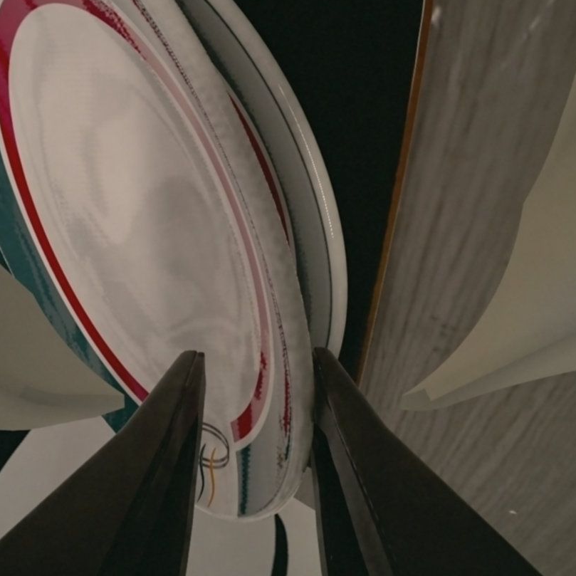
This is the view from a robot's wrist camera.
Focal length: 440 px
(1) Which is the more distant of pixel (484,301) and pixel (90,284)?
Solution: Pixel (90,284)
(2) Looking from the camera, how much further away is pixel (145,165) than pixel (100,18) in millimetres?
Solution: 23 millimetres
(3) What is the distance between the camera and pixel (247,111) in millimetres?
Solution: 114 millimetres
